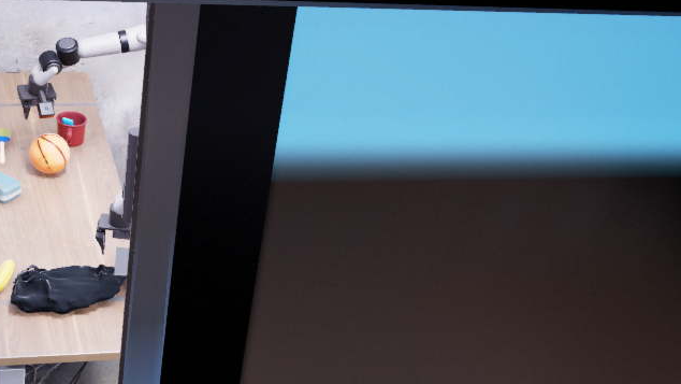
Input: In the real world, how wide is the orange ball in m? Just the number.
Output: 0.12
